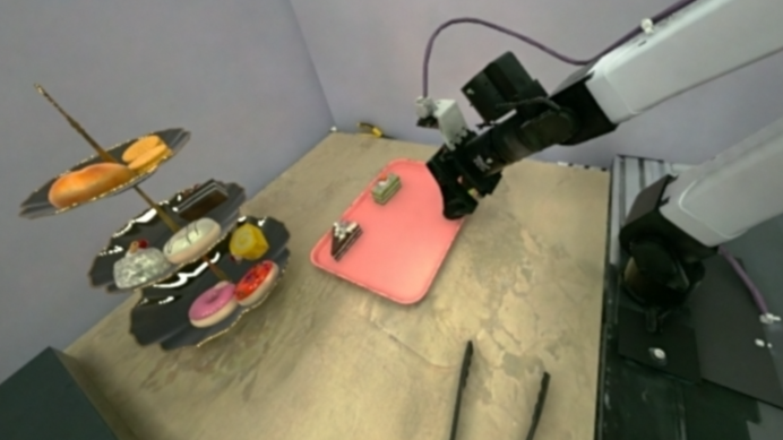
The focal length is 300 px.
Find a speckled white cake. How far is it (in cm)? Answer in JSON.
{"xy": [154, 265], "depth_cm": 36.6}
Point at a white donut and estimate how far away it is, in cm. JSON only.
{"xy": [198, 232], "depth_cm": 38.4}
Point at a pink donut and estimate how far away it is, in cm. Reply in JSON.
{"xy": [220, 304], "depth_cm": 43.5}
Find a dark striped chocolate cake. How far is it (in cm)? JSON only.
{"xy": [198, 208], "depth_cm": 45.6}
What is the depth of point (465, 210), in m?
0.454
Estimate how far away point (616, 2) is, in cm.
45.4
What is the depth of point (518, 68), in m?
0.342
